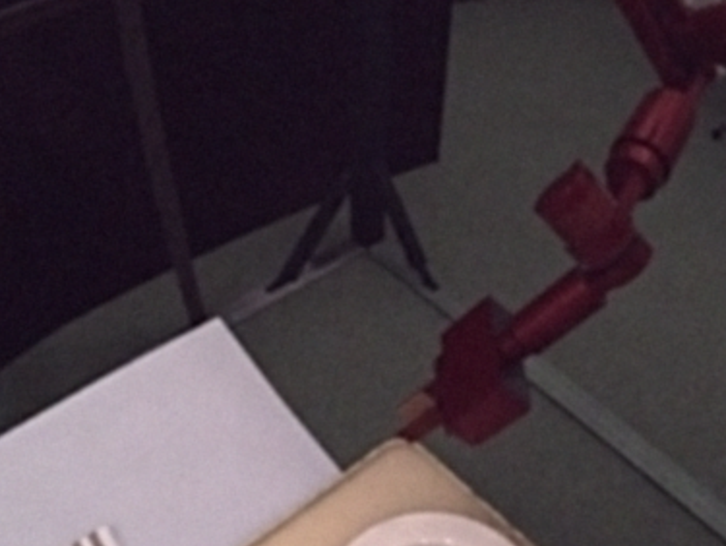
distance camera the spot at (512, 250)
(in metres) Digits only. 1.97
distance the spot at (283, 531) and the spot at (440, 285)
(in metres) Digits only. 1.27
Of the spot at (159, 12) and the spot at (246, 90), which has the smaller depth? spot at (159, 12)
